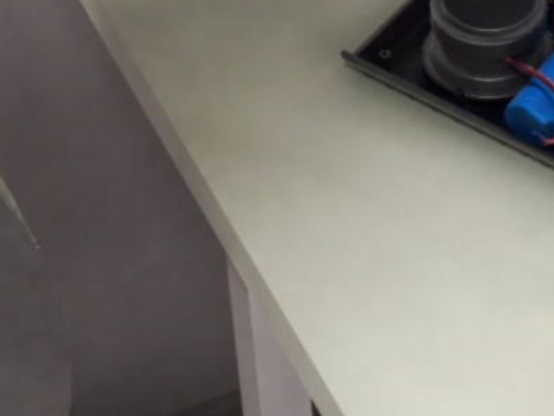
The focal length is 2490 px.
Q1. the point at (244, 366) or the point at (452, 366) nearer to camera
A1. The point at (452, 366).

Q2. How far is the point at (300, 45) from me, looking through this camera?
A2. 96.9 cm.

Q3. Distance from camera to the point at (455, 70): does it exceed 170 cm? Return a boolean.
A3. False

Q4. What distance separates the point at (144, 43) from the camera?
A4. 97.4 cm.

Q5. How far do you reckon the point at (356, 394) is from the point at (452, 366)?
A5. 3.5 cm.

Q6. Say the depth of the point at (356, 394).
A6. 85.3 cm.

